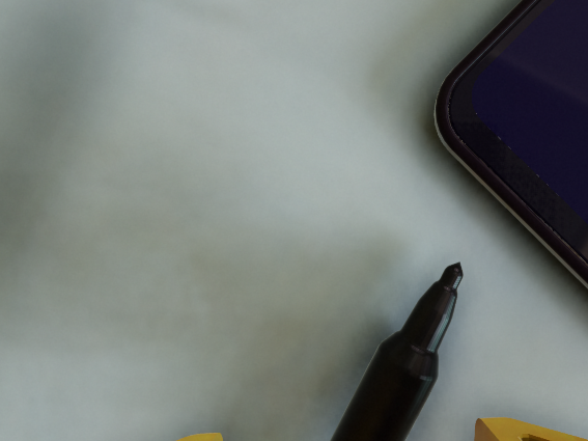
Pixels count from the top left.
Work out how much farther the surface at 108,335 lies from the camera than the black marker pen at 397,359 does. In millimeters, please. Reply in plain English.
Close to 29 millimetres.
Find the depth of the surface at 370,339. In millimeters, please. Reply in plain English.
Roughly 101 millimetres from the viewpoint.
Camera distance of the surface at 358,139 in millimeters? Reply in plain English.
97 millimetres or so.
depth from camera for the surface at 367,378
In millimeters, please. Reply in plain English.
The surface at 367,378 sits about 90 millimetres away.
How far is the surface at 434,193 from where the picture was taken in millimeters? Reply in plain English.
It's about 94 millimetres away.
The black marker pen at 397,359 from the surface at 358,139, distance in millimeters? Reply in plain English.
That's roughly 43 millimetres.
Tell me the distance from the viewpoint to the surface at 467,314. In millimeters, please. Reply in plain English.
The depth is 95 millimetres.
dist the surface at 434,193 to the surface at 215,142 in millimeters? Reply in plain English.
Close to 47 millimetres.
